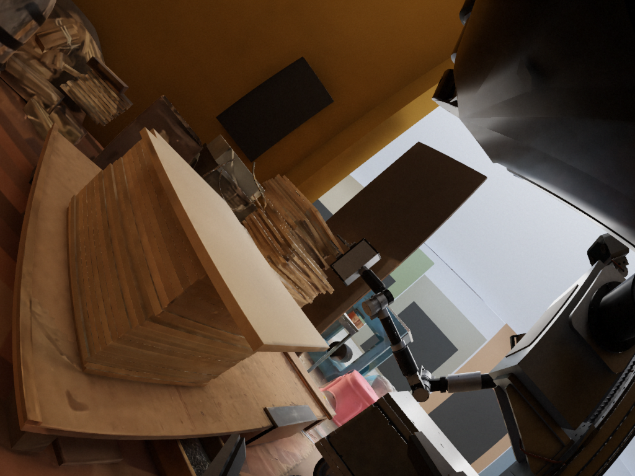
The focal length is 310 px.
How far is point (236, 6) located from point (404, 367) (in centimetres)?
148.5

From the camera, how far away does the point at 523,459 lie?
47.6 cm

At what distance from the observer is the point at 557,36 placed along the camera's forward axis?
0.014m

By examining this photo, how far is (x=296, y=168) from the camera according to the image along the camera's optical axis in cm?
136.1

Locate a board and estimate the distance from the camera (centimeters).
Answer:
[133,149], 44.1 centimeters

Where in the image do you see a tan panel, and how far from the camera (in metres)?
(270, 330), 0.256 metres

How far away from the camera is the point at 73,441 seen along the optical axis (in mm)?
257

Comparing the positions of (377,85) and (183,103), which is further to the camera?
(377,85)

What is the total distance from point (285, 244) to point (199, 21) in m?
0.959

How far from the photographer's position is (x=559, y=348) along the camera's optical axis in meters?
0.416

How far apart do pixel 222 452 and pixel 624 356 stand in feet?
2.032

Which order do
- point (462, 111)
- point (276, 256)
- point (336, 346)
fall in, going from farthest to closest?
point (336, 346) > point (276, 256) > point (462, 111)

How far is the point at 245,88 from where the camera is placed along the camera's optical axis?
1.200 metres

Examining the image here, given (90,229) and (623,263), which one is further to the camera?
(623,263)

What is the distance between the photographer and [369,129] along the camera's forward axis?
1343 mm

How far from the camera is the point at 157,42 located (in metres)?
0.948

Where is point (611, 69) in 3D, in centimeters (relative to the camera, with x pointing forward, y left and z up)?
(1.0, -1.6, 0.9)

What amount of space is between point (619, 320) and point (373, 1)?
1.568 metres

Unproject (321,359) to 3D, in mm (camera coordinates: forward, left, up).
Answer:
(1691, -23, -693)
